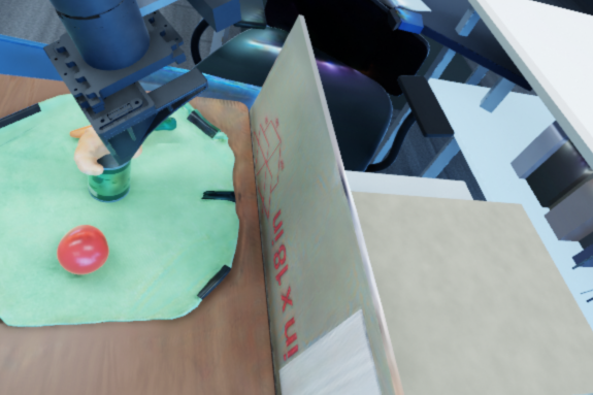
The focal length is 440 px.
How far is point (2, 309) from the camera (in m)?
0.377
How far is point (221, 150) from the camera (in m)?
0.573
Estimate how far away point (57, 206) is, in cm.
45.7
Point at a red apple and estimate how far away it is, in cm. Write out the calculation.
Location: (86, 250)
Endpoints: (66, 233), (99, 267)
Size in the image = sqrt((99 - 66)^2 + (267 - 233)^2) = 47 px
Physical size ≈ 4.4 cm
Distance = focal length * physical size / size in the image = 440 * 4.4 / 47 = 41.2 cm
